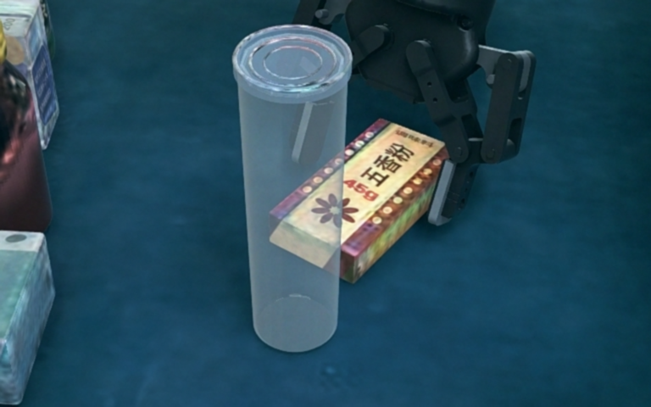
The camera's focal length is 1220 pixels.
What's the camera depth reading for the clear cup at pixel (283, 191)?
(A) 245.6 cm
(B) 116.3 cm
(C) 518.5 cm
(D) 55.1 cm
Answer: (D)
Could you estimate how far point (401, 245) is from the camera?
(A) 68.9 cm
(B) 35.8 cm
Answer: (A)
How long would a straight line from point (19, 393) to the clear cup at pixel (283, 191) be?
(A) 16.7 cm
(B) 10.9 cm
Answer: (A)
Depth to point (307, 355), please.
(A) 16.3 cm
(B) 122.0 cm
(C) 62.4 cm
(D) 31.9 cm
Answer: (C)
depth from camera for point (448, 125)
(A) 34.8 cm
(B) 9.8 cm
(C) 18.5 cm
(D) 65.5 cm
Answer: (D)
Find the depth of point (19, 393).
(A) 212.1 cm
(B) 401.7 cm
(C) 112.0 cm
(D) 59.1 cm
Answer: (D)
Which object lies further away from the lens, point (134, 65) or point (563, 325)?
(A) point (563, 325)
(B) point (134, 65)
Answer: (B)
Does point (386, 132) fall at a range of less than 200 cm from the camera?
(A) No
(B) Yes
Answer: (B)
